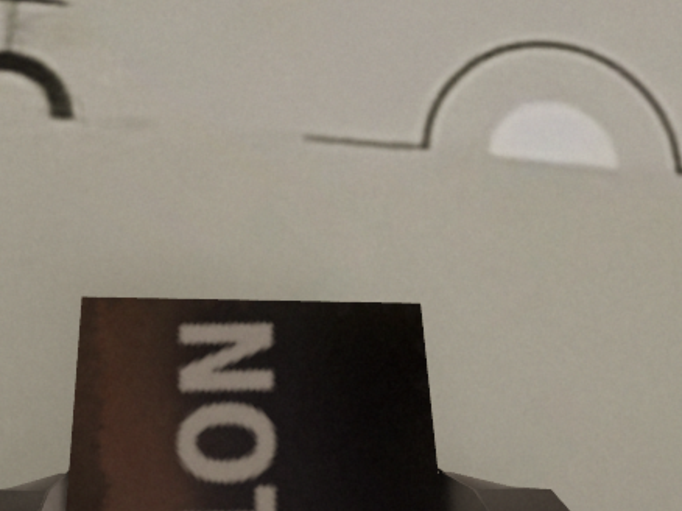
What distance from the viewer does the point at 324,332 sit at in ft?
0.75

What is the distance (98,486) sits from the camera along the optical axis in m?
0.22

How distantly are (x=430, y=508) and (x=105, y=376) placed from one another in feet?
0.20

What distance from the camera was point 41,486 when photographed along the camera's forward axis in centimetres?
19.8

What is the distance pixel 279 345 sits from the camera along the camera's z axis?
22.7 centimetres

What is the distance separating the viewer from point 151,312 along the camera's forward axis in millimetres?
226

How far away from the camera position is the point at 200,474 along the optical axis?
0.22 meters

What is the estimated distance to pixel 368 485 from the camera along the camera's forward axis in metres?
0.22

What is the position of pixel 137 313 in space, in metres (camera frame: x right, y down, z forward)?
(-0.037, 0.011, 0.226)

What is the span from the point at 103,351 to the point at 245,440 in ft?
0.10

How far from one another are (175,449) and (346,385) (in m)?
0.03

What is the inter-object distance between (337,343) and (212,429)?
1.08 inches

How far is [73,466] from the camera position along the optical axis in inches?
8.61

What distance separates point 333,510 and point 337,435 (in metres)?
0.01

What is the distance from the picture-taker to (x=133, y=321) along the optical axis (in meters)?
0.23

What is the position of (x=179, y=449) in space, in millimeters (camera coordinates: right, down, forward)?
(-29, 34, 221)

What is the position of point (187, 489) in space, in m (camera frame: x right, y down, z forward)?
(-0.027, 0.041, 0.220)
